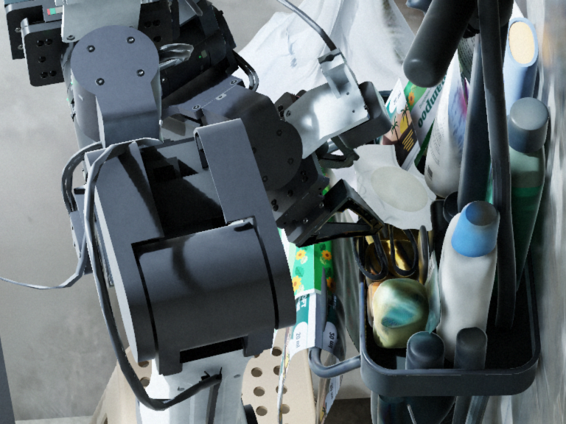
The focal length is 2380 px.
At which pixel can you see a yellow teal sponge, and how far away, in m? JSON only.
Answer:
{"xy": [385, 310], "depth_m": 1.952}

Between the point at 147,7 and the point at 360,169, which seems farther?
the point at 360,169

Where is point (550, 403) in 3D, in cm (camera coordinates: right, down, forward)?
(21.4, 15.4, 191.1)

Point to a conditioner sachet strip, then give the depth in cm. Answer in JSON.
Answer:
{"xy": [337, 347], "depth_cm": 203.2}

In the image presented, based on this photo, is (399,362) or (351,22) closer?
(399,362)

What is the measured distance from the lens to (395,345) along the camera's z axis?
1976 millimetres

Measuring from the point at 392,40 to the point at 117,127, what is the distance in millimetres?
903

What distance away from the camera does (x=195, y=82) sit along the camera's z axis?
188.1cm

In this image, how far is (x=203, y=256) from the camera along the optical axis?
50.83 inches

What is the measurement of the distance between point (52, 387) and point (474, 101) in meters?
1.51

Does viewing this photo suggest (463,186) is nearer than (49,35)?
No

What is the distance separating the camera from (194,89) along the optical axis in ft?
6.14

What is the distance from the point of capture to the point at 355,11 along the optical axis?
2.33 m

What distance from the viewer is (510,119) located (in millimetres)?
1848

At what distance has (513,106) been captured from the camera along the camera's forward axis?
1850 millimetres

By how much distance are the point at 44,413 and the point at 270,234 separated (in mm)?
2061

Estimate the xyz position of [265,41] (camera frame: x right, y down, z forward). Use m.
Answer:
(-0.018, -0.173, 2.404)

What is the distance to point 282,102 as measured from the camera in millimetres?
1973

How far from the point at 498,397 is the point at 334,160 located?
0.35 metres
